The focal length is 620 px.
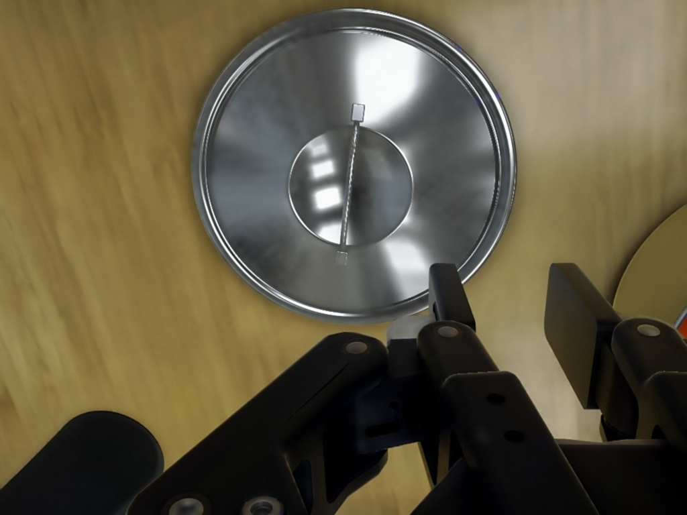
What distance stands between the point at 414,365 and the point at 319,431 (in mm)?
28

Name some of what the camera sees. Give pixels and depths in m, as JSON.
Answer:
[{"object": "silver lid", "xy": [373, 97], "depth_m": 0.212}]

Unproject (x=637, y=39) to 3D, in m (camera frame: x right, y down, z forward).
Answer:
(0.099, -0.074, 0.210)

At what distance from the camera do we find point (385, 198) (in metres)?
0.23

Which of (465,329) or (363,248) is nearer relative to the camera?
(465,329)

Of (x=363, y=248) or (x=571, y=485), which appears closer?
(x=571, y=485)

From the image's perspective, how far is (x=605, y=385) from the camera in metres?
0.13

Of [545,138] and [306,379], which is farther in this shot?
[545,138]

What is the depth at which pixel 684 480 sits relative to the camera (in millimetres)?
86

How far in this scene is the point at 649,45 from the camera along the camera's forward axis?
0.691 ft

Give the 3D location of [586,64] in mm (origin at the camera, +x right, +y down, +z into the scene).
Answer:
(84, -67, 214)

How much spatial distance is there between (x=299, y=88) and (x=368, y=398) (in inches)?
5.16

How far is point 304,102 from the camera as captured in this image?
0.705ft

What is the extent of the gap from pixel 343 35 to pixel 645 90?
107 millimetres

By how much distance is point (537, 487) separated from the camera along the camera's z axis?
0.251ft

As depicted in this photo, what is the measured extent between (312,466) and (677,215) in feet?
0.59

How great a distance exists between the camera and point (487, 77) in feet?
0.70

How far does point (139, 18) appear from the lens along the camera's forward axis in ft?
0.72
